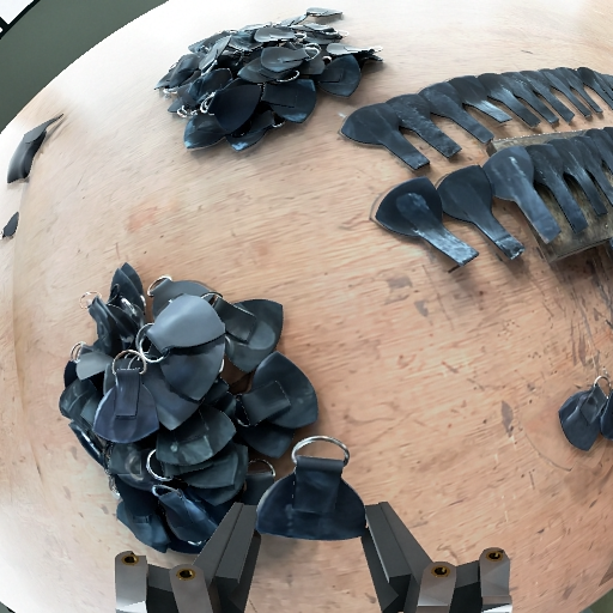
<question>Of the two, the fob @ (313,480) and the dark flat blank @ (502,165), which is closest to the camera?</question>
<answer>the fob</answer>
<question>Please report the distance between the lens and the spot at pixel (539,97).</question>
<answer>approximately 216 millimetres</answer>
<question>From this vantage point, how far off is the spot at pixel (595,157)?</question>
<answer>approximately 174 millimetres</answer>
